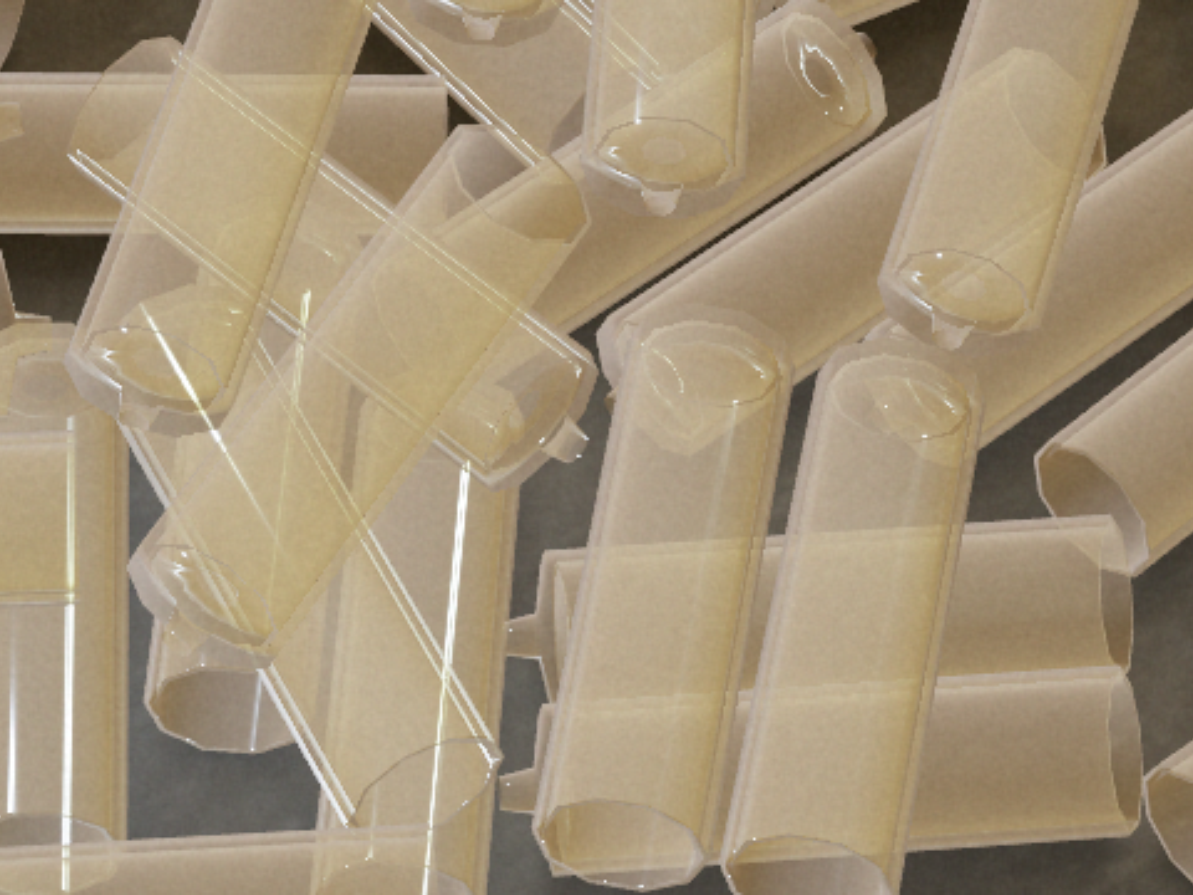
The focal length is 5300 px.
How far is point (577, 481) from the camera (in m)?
0.470
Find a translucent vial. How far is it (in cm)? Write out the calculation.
Position in the image: (664, 80)
Endpoints: (584, 101), (750, 112)
Span in pixels = sqrt((750 - 584)**2 + (112 - 101)**2) = 166 px
Real span ~ 1.5 cm
Distance = focal length * real span / span in pixels = 5300 * 1.5 / 166 = 47.9 cm
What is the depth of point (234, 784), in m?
0.450
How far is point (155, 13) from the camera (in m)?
0.498
